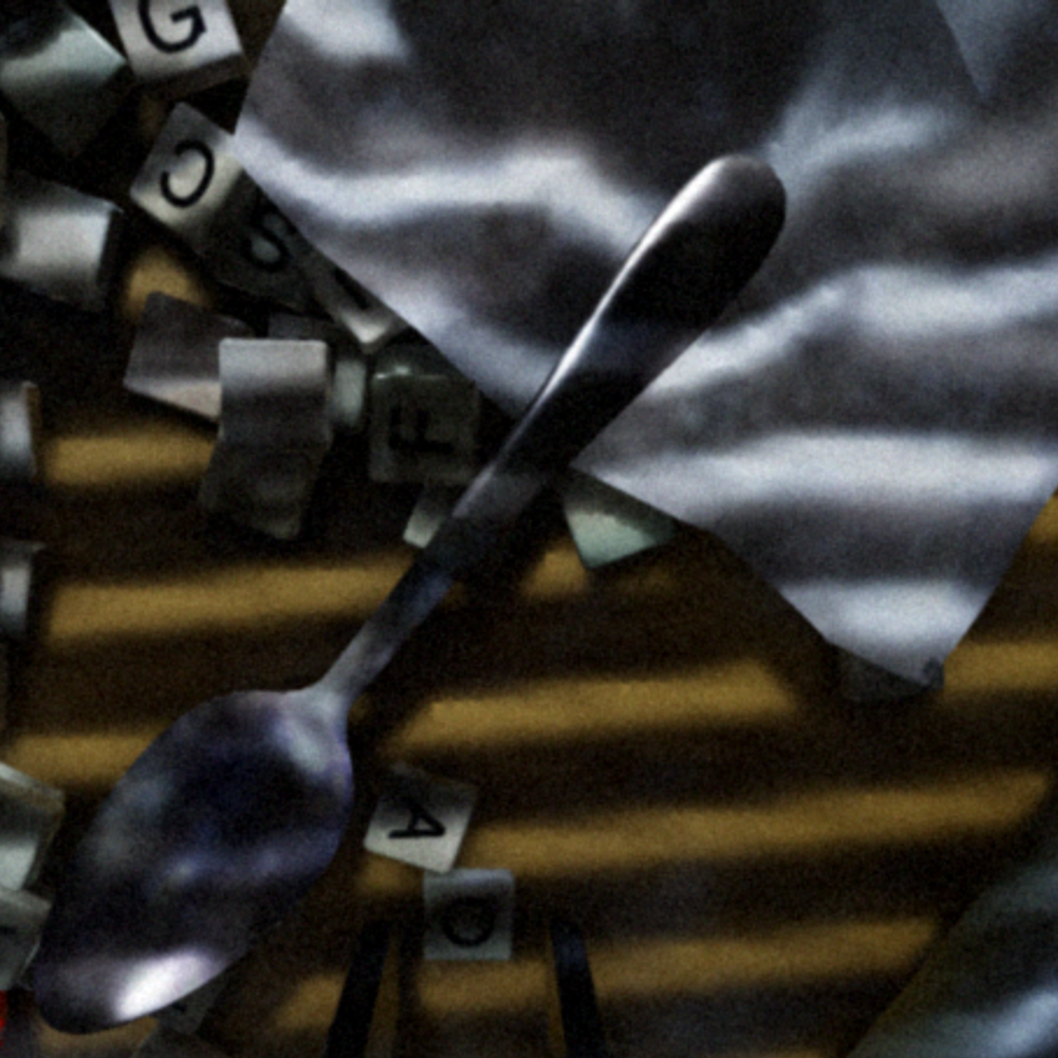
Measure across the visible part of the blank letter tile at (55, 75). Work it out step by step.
Physical span: about 1.9 cm
Endpoints: (21, 114), (96, 32)
Span in the image = sqrt((96 - 21)^2 + (114 - 32)^2) = 111 px
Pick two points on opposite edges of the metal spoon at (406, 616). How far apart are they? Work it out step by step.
Physical span: about 19.3 cm
Endpoints: (46, 1022), (784, 192)
Span in the image = sqrt((784 - 46)^2 + (1022 - 192)^2) = 1111 px
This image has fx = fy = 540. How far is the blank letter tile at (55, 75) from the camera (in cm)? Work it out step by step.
Distance from the camera = focal length * physical span / span in the image = 540 * 1.9 / 111 = 9.2 cm
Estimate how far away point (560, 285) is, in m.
0.10
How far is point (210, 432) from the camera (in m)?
0.10
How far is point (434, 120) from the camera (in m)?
0.09
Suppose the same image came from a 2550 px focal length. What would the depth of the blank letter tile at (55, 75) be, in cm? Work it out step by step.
Distance from the camera = focal length * physical span / span in the image = 2550 * 1.9 / 111 = 43.6 cm
